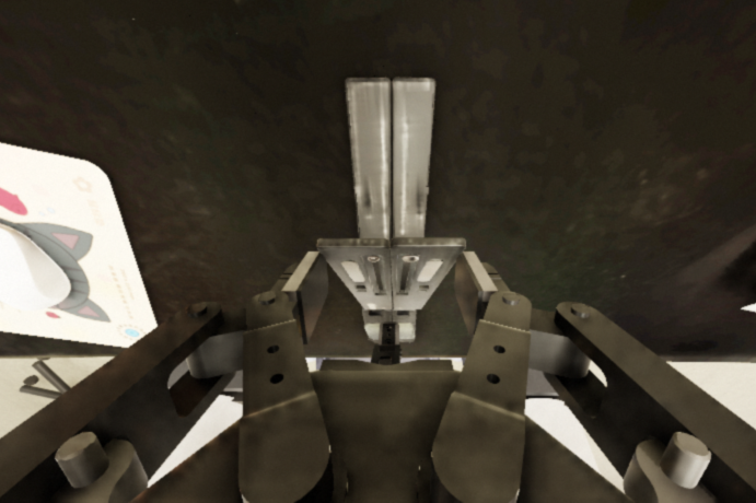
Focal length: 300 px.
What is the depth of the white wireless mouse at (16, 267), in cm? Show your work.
Actual size ~ 6.4 cm
Edge pixels: (0, 300), (30, 240)
Size in pixels = sqrt((30 - 0)**2 + (300 - 240)**2) = 67 px
Distance = focal length * actual size / size in pixels = 300 * 6.4 / 67 = 28.7 cm
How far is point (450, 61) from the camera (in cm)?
19.9
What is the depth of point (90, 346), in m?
0.381
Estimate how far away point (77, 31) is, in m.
0.188
